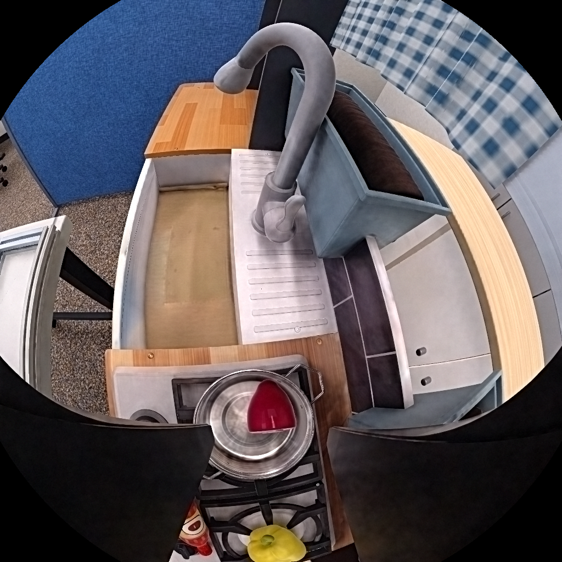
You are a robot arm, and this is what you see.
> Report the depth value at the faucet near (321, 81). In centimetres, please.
Its depth is about 11.5 cm.
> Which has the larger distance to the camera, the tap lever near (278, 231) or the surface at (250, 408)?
That's the tap lever near (278, 231).
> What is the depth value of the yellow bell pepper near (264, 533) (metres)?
0.111 m from the camera.
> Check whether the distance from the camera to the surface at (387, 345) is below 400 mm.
yes
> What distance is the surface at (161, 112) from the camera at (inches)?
I'd say 20.6 in.
